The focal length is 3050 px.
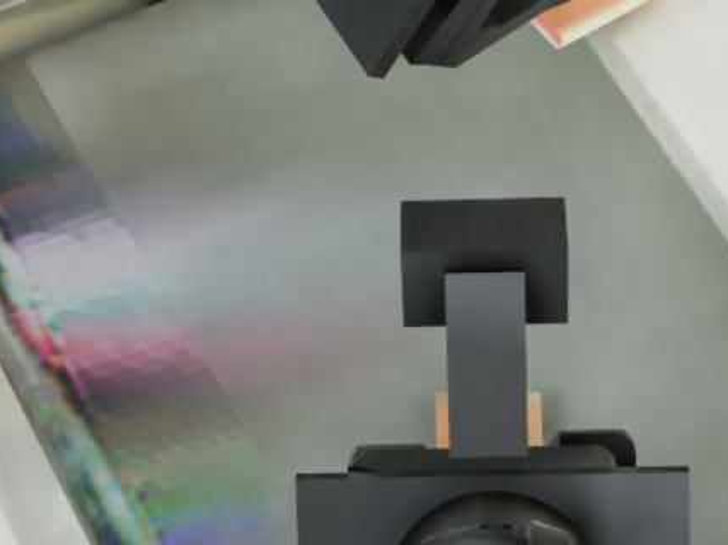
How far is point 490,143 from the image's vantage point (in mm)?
1009

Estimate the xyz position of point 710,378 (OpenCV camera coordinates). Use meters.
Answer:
(0.108, 0.033, 0.949)

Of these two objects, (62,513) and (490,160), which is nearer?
(62,513)

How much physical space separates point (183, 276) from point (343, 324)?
0.06 metres

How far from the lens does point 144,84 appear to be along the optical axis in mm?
1028

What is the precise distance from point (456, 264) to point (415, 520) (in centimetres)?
7.2

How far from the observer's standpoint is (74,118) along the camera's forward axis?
101.8cm

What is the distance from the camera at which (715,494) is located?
0.92 meters

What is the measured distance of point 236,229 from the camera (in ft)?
3.24

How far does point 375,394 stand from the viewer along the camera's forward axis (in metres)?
0.95

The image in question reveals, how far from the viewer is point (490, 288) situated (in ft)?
2.51

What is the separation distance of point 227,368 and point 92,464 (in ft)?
0.19

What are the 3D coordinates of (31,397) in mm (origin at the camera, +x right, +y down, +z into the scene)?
(-103, 39, 942)

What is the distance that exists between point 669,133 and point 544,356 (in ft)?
0.27

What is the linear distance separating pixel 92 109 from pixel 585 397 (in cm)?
19.9

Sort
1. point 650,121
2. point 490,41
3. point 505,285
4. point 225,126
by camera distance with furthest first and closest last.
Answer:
point 225,126 → point 650,121 → point 490,41 → point 505,285

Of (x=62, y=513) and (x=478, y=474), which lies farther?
(x=62, y=513)

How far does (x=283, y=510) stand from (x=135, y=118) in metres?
0.17

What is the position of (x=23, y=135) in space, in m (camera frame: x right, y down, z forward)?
(-0.113, -0.046, 1.014)

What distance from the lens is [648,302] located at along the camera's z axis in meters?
0.97

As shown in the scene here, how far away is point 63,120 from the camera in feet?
3.34

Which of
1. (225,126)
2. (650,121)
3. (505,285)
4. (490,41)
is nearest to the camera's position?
(505,285)
